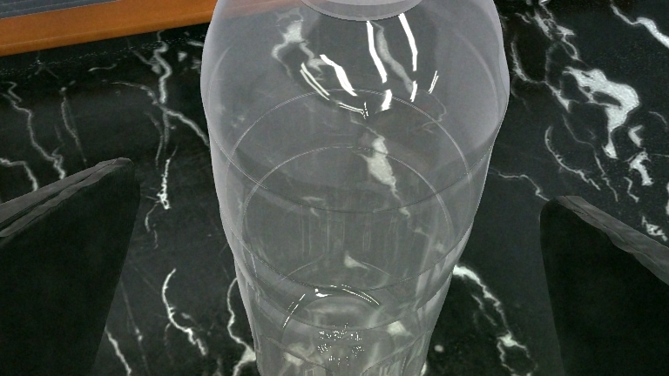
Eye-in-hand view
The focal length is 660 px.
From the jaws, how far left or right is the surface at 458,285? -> 2in to the right
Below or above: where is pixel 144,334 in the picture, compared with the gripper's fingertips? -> below
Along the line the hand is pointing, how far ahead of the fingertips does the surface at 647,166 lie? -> 4in
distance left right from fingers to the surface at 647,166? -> 6in to the right
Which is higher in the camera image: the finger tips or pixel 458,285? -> the finger tips
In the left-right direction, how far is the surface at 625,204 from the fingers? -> 5in to the right
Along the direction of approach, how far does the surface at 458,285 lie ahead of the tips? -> 2in
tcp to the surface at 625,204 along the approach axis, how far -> 4in
